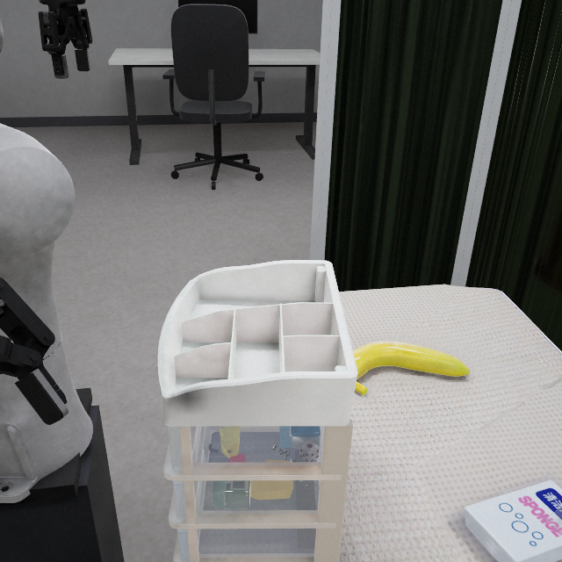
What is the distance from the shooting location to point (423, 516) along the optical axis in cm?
61.9

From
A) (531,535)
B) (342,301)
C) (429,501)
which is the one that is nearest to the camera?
(531,535)

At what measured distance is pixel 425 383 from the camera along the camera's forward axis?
2.709 feet

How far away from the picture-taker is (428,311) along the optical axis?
1007 millimetres

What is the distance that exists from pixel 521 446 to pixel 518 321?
0.318m

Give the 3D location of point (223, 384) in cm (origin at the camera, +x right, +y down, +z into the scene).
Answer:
(-4.5, 8.1, 45.0)

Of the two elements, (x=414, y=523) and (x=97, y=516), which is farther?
(x=97, y=516)

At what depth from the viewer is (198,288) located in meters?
0.637

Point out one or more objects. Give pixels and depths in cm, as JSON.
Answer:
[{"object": "yellow banana", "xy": [443, 366], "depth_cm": 82.8}]

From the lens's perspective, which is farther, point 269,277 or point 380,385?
point 380,385

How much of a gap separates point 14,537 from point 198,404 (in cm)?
38.1

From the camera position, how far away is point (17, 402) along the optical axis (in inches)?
23.61

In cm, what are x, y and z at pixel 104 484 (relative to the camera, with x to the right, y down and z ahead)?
(-23.9, 27.5, 77.1)

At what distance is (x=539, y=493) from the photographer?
2.043 ft

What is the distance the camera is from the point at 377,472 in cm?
67.3

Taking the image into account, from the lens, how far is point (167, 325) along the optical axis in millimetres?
550

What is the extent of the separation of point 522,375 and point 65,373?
638 millimetres

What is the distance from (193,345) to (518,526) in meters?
0.380
